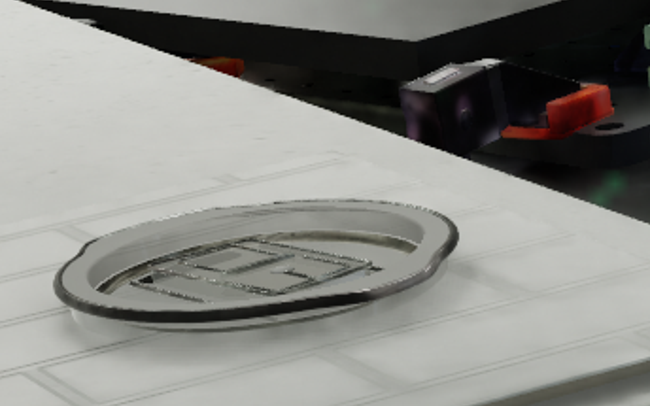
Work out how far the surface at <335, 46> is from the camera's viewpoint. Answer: roughly 47.0 in
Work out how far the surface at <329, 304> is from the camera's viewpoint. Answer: roughly 25.7 in
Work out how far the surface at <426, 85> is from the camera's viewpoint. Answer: roughly 43.3 in
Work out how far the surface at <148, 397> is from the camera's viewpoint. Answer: roughly 24.6 in
